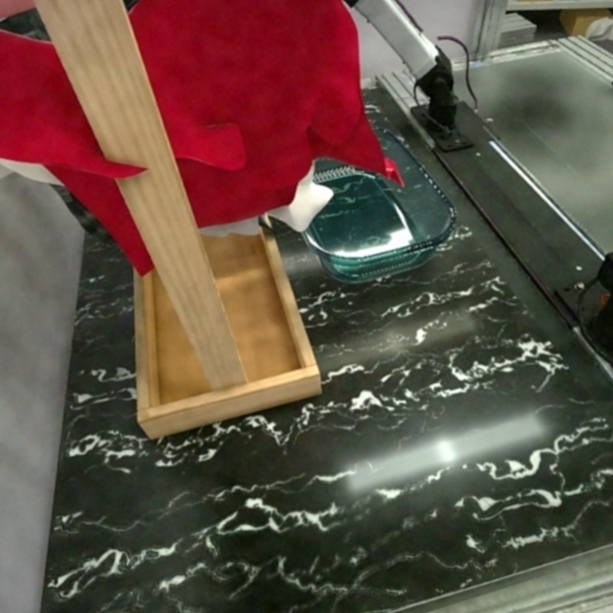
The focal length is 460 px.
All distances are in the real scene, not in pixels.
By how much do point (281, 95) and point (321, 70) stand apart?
0.04m

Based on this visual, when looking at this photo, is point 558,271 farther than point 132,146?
Yes

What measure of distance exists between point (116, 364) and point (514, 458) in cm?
56.6

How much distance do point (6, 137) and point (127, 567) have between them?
455mm

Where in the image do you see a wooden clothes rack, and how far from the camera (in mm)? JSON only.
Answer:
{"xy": [200, 352], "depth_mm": 529}

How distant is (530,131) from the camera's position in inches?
40.14

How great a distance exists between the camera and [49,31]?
0.889 ft

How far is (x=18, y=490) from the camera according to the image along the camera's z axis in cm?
52.7

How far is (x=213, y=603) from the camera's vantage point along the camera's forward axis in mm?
488

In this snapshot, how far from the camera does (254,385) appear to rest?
0.59 metres

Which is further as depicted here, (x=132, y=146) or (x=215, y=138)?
(x=215, y=138)

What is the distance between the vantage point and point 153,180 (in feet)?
1.17

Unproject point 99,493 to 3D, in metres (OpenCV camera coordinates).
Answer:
(-0.258, 0.232, 0.572)

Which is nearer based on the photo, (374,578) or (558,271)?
(374,578)

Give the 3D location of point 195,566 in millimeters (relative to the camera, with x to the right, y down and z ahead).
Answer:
(-124, 289, 513)

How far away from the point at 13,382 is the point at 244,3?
19.77 inches

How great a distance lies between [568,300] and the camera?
70.2cm

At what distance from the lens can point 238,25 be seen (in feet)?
1.18
